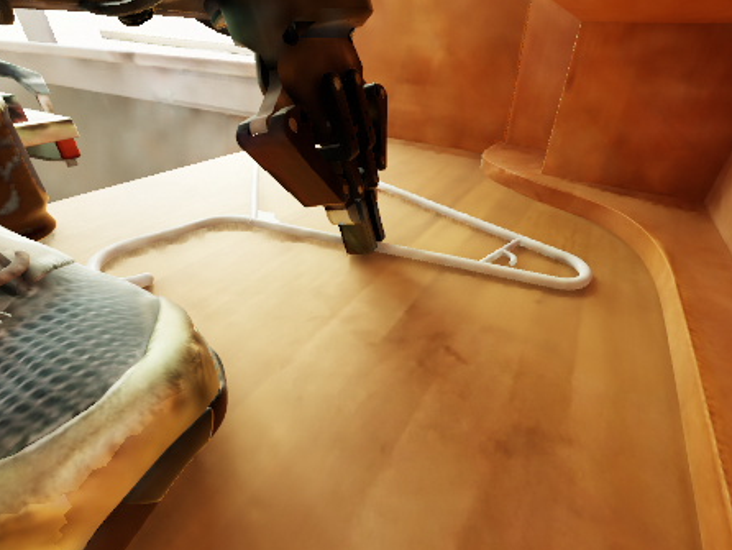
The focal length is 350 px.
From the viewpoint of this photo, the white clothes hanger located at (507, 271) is 0.208 meters away.
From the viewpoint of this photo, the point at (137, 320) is 0.113 meters away.
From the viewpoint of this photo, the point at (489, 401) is 0.141 meters away.
